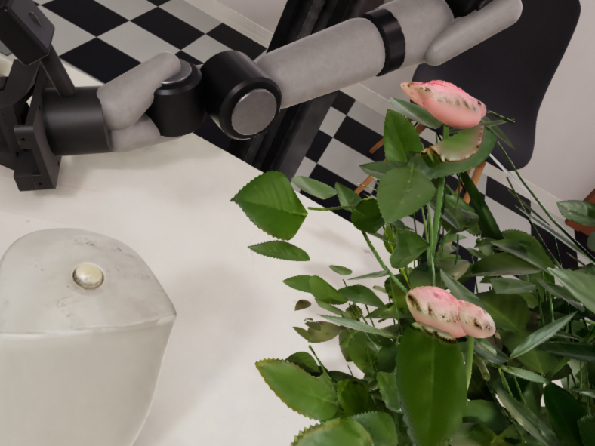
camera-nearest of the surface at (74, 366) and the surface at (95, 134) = the surface at (74, 366)
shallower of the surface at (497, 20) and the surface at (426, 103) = the surface at (426, 103)
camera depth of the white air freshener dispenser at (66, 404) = 23.2 cm
